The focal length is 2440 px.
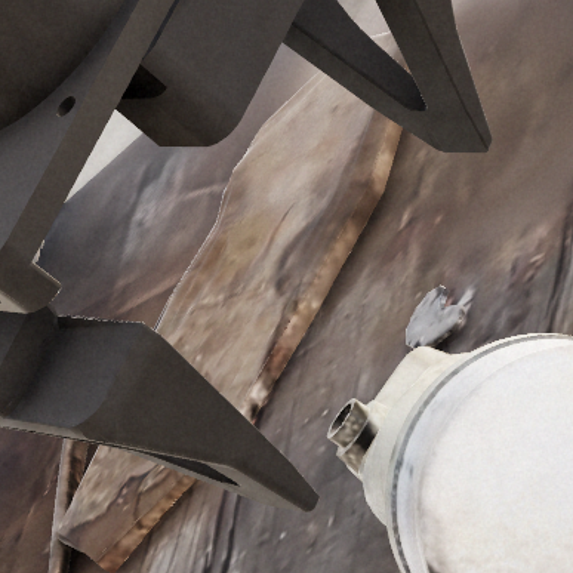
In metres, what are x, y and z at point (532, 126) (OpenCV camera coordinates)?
(0.063, -0.041, 0.628)

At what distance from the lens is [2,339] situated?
0.407 metres

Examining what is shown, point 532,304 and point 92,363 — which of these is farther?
point 532,304

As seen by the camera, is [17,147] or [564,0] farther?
[564,0]

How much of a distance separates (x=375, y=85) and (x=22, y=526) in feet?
1.029

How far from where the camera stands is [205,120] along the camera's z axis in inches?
15.85

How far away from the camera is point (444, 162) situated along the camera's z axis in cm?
65.9

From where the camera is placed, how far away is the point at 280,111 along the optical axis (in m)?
0.761

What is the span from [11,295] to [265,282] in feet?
1.009

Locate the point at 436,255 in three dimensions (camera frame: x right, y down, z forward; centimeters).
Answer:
(3.9, -0.8, 63.0)

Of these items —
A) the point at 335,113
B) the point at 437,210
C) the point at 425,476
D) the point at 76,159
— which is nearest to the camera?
the point at 76,159

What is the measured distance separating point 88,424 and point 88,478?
318 millimetres

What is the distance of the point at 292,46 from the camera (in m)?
0.481

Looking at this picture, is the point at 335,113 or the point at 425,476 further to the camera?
the point at 335,113

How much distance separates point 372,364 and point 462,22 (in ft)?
0.429

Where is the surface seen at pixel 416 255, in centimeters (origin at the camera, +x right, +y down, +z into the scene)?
(3.4, -0.8, 63.9)

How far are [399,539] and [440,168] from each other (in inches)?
8.35

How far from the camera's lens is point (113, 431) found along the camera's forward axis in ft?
1.288

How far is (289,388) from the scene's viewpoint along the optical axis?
0.655 metres

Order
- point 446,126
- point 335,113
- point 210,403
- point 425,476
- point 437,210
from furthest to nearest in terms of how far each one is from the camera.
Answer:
point 335,113, point 437,210, point 446,126, point 425,476, point 210,403

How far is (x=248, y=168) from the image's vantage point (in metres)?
0.754

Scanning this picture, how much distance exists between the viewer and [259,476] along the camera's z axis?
43.6 centimetres

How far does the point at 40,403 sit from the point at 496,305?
0.207 m
